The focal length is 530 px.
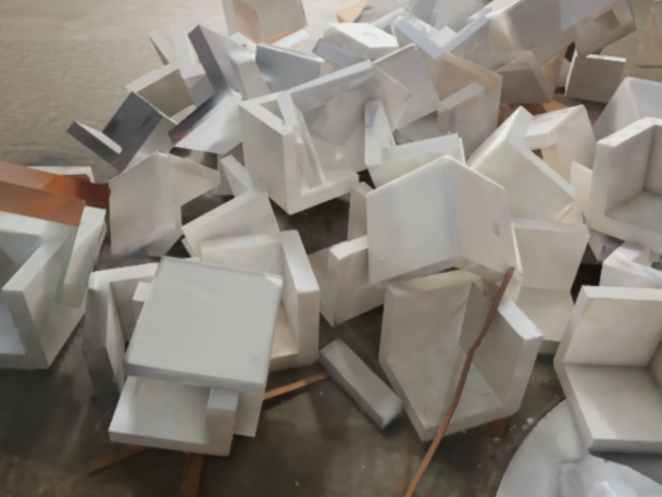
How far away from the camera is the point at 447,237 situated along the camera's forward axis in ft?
2.29

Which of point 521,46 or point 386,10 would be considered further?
point 386,10

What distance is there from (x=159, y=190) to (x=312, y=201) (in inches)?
10.66

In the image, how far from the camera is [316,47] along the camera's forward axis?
3.269 feet

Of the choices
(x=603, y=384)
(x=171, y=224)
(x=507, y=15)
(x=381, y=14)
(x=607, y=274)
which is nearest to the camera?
(x=603, y=384)

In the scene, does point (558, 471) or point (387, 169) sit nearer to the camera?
point (558, 471)

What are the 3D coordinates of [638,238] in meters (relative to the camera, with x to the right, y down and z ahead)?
(0.505, -0.016, 0.867)

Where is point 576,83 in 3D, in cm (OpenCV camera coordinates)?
(83.3, -56.0, 177.2)

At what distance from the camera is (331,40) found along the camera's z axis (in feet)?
4.20

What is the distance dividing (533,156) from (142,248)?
28.76 inches

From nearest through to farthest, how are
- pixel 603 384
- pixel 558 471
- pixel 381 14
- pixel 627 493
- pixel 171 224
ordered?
1. pixel 627 493
2. pixel 558 471
3. pixel 603 384
4. pixel 171 224
5. pixel 381 14

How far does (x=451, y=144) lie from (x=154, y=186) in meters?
0.52

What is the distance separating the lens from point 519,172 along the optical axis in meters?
0.90

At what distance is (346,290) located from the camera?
0.84 metres

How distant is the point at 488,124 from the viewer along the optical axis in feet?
3.51

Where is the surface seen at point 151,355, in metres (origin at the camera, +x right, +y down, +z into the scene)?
(-0.199, 0.118, 0.603)

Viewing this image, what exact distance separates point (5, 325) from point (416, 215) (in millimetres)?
667

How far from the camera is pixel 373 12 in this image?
4.916 ft

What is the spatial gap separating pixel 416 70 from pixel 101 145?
0.70m

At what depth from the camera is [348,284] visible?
0.83m

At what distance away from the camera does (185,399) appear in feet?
2.38

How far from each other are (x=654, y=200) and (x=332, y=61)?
62.3 centimetres
